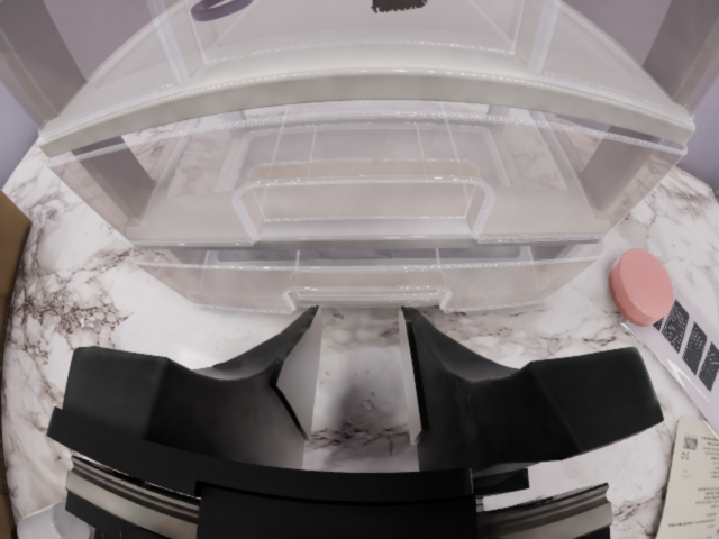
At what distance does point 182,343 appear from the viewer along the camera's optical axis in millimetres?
175

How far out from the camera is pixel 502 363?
0.163 m

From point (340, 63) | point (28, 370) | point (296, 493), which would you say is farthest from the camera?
point (28, 370)

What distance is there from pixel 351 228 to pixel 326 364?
0.278 ft

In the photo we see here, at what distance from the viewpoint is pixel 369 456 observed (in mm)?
145

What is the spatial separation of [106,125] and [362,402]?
16.3 centimetres

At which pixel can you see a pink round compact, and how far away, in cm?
(644,275), 16.1 cm

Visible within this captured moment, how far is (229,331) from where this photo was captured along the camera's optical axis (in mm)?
178

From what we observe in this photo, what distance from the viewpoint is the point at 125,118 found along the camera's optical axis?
62mm

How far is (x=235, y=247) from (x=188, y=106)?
0.069 meters

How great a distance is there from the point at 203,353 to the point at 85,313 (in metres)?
0.125

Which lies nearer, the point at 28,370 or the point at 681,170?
the point at 28,370

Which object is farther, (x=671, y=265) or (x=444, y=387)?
(x=671, y=265)

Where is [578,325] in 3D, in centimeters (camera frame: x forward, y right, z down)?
(16.9, 14.0, 3.6)

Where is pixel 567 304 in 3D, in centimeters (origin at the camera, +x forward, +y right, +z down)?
(17.6, 13.5, 2.3)

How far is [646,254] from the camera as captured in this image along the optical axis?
6.63 inches

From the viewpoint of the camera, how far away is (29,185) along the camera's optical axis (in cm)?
27.8

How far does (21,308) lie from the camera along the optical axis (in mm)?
189
